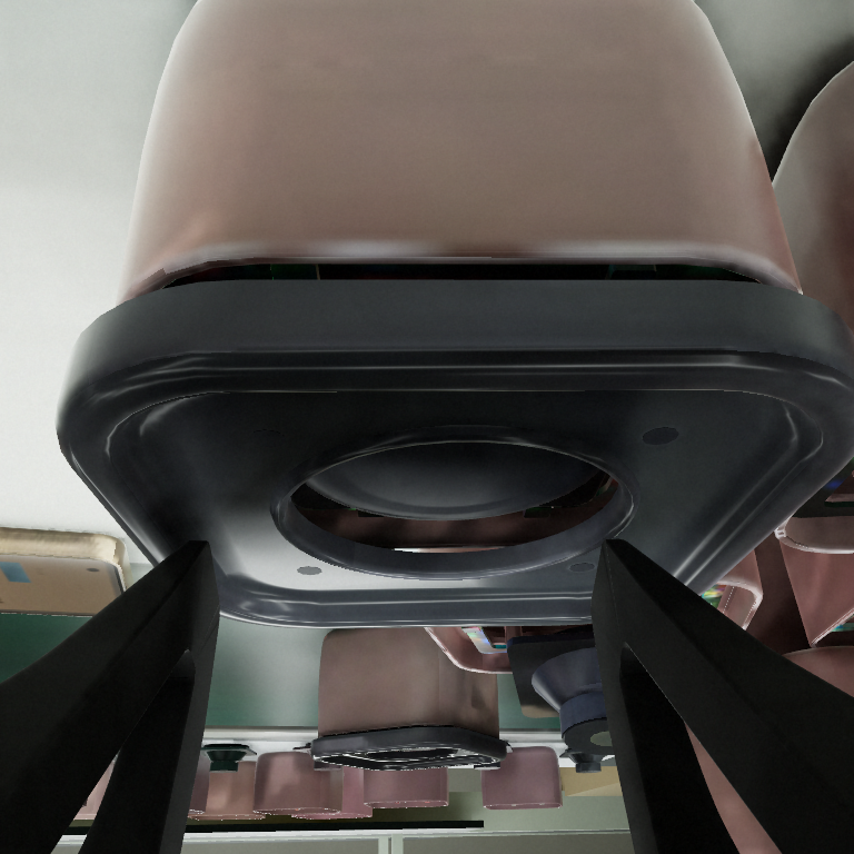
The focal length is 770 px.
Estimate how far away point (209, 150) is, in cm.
8.5
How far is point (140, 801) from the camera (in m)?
0.089
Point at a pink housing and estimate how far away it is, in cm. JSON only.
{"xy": [520, 781], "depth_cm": 81.6}
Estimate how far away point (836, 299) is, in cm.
11.5
